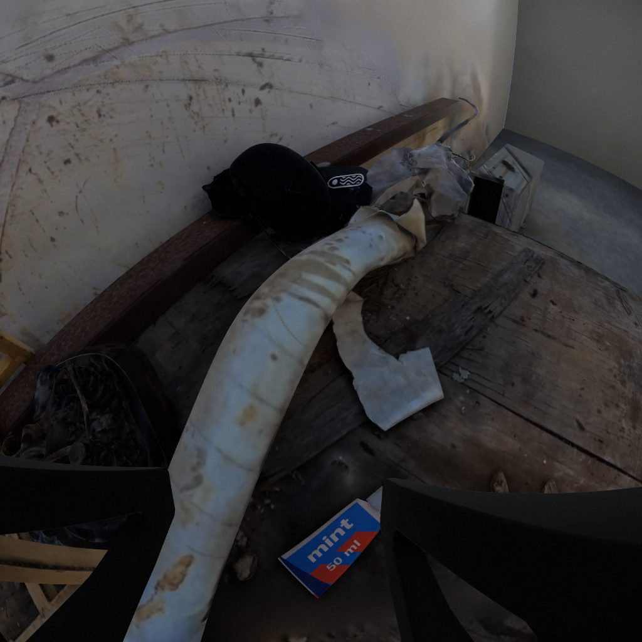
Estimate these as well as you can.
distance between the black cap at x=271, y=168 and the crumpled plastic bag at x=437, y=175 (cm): 23.6
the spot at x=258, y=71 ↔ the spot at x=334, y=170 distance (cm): 25.6
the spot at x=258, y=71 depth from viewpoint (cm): 46.6
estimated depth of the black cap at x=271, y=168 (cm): 42.2
